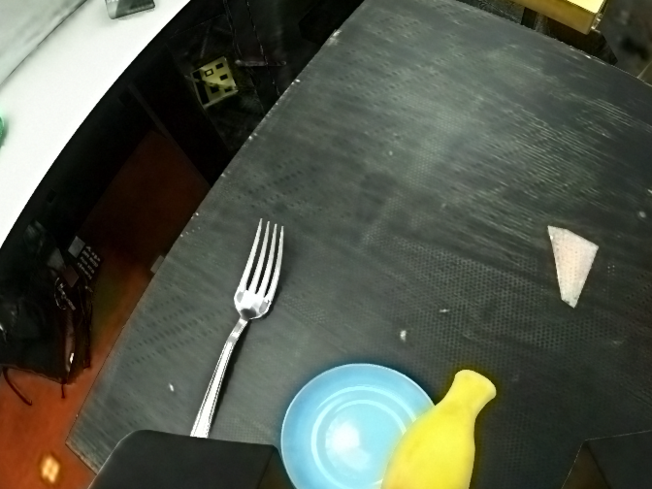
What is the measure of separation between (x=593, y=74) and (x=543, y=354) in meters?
0.245

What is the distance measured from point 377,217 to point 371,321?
0.237ft

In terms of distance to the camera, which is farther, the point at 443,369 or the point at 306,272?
the point at 306,272

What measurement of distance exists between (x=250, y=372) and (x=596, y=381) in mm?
225

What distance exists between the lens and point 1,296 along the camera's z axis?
0.991 metres

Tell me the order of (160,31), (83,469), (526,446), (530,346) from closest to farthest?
(526,446) < (530,346) < (160,31) < (83,469)

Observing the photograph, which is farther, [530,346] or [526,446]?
[530,346]

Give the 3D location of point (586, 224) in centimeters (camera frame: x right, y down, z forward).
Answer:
(18.1, -1.4, 29.2)

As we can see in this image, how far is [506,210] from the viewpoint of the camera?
30.6cm

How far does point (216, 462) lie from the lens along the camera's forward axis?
1.78 inches

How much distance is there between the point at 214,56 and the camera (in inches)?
52.81

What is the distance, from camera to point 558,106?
0.328 m

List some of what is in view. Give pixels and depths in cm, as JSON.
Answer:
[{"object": "yellow banana toy", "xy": [439, 458], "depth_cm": 12.5}]

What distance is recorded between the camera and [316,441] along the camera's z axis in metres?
0.273

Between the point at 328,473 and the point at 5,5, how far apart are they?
0.717 m

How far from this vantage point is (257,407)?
0.291 meters

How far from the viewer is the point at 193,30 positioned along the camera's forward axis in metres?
1.408

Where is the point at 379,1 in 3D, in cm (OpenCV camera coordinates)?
(4.3, -22.8, 39.8)
